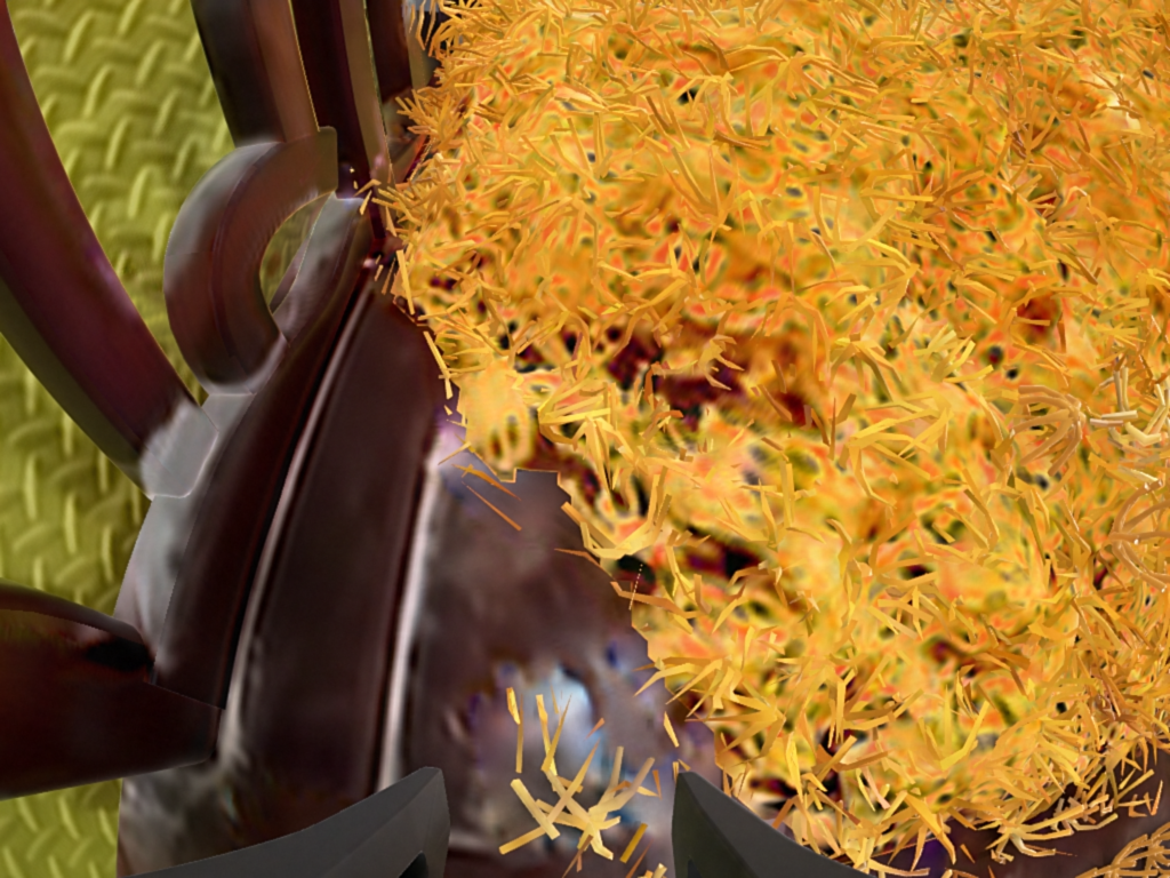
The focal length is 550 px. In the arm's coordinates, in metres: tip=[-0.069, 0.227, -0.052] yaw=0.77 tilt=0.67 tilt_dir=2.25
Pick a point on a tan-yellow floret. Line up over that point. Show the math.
Tan-yellow floret: at (1066, 413)
Spot straight below the gripper: (553, 791)
Gap right in the picture ≈ 0.111 m
Gap up in the picture ≈ 0.063 m
Picture right, in the arm's axes = (cos(yaw), sin(yaw)) = (cos(0.77), sin(0.77)) = (0.718, 0.696)
Picture up, in the arm's axes = (-sin(yaw), cos(yaw)) = (-0.696, 0.718)
Move = gap right × picture right + gap up × picture up = 0.111 × (0.718, 0.696) + 0.063 × (-0.696, 0.718) = (0.036, 0.122) m
Goal = tip + move = (-0.069, 0.227) + (0.036, 0.122) = (-0.033, 0.349) m
Length of the move = √(0.036² + 0.122²) = 0.127 m
Already lined up (within 0.02 m)? 0.127 ≥ 0.02, so no
